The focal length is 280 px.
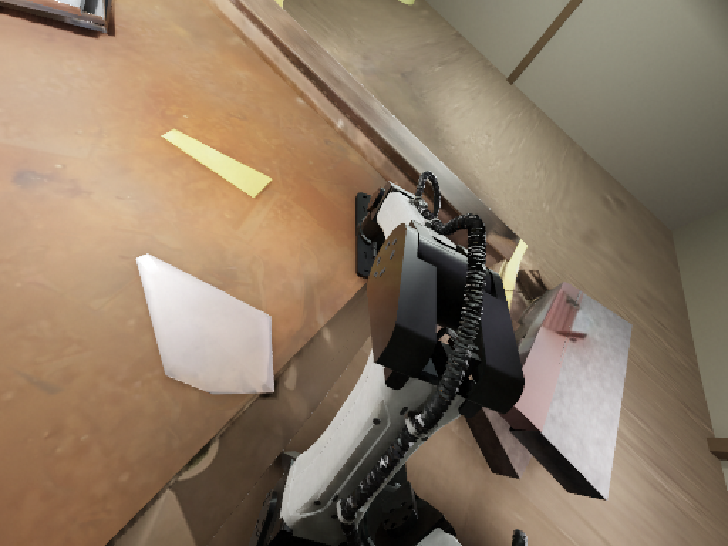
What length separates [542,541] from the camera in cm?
119.4

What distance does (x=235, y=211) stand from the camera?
482 mm

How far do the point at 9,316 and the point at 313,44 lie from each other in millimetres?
706

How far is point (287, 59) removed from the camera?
638 mm

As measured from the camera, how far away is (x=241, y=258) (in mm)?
449

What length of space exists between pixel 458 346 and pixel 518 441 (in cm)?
138.4

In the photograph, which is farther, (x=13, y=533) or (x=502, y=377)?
(x=13, y=533)

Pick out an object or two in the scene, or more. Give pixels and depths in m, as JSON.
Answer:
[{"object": "yellow strip", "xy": [216, 164], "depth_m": 0.505}, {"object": "pinkish-grey offcut", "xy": [232, 339], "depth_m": 0.391}, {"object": "metal plate", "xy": [93, 14], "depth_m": 0.509}]

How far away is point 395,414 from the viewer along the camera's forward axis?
0.567 feet

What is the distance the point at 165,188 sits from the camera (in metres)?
0.45

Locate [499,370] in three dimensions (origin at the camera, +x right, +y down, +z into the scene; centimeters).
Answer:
(7.9, 5.7, 16.5)

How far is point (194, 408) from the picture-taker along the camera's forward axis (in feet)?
1.12

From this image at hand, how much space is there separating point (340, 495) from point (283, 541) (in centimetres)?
6.9

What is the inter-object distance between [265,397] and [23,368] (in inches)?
9.89

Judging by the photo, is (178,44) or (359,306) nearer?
(359,306)

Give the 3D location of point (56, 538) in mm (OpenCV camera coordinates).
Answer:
(-284, 245, 261)

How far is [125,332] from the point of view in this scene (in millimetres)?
349

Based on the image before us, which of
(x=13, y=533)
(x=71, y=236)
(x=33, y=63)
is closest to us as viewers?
(x=13, y=533)
